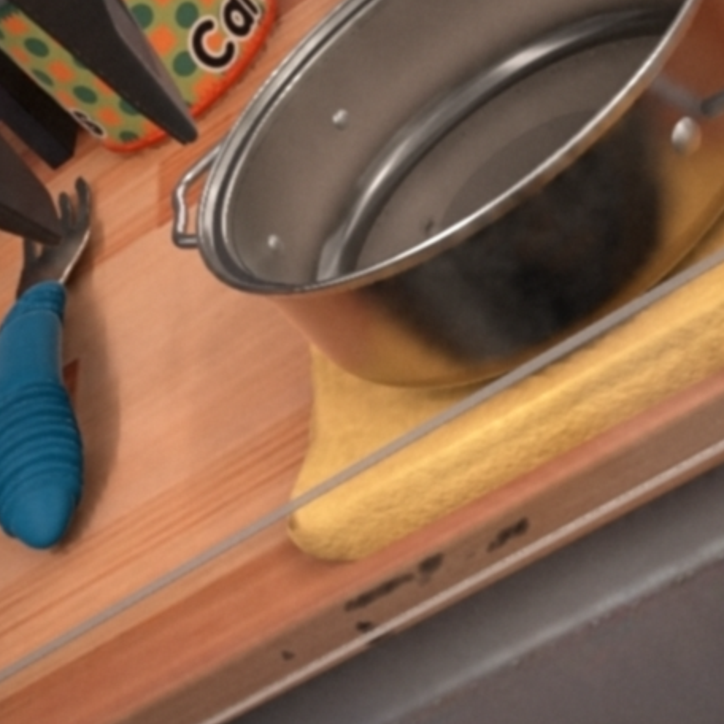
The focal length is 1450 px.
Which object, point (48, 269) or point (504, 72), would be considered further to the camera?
point (48, 269)

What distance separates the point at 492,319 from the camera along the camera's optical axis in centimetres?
21.3

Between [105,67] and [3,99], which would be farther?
[3,99]

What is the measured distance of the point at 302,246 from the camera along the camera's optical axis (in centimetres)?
27.3

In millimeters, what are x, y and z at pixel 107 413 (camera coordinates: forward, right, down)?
(321, -56, 11)

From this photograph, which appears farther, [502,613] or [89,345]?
[89,345]

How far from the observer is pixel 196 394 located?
303mm

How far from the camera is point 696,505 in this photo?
25.9cm

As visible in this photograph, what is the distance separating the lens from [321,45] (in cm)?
27.9

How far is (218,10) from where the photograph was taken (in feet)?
1.25

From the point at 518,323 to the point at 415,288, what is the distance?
0.02 metres

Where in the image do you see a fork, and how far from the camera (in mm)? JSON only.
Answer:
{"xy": [24, 440], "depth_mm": 301}

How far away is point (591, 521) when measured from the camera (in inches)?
9.03

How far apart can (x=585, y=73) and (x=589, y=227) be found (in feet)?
0.24

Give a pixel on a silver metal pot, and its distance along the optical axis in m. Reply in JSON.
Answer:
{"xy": [512, 138], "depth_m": 0.271}

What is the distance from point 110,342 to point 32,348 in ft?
0.08

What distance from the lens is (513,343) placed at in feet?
0.71

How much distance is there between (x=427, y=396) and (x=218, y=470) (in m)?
0.06

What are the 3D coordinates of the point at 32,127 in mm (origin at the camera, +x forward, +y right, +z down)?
(420, -96, -68)
